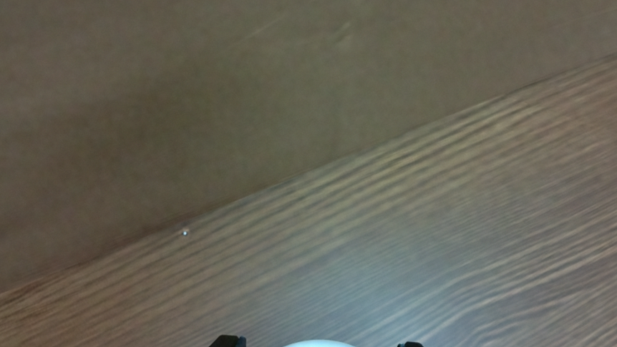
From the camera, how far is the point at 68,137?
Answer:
Depth: 249 millimeters.
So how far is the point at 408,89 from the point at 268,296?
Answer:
Best guess: 178 millimeters.
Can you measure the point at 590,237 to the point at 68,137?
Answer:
Best guess: 341 millimeters.
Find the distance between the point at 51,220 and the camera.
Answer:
Its depth is about 286 millimeters.
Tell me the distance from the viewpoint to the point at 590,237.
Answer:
334 millimeters, roughly.
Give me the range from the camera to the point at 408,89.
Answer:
Somewhere near 350 millimeters.
